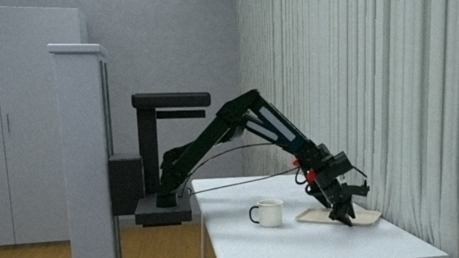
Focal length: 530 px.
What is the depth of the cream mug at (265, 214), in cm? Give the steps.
Real size ~ 10.0 cm
Edges: (249, 214), (282, 214)
Apparent size = 282 - 249 = 33 px
Depth = focal length * real size / apparent size = 530 * 10.0 / 33 = 160.6 cm
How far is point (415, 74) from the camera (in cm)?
143.7
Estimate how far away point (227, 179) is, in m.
2.593
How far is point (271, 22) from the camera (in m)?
3.234
